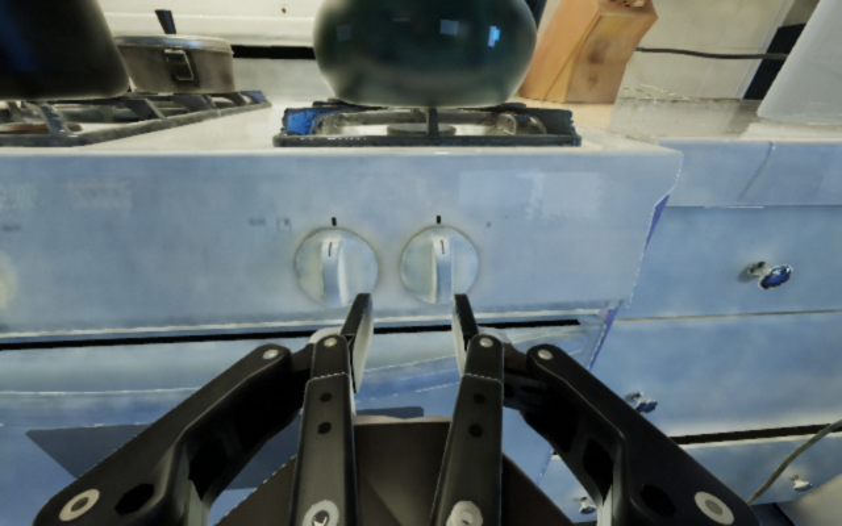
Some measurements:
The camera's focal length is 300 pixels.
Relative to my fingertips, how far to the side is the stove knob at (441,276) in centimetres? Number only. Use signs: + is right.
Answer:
+1.8
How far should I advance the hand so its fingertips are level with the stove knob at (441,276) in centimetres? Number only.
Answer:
4.6
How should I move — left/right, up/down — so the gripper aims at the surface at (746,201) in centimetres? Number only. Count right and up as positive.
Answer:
[+30.5, +3.0]
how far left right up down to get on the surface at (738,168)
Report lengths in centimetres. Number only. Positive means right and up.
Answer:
[+27.9, +5.9]
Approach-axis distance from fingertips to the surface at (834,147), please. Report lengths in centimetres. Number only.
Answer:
13.9
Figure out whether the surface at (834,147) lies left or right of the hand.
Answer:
right
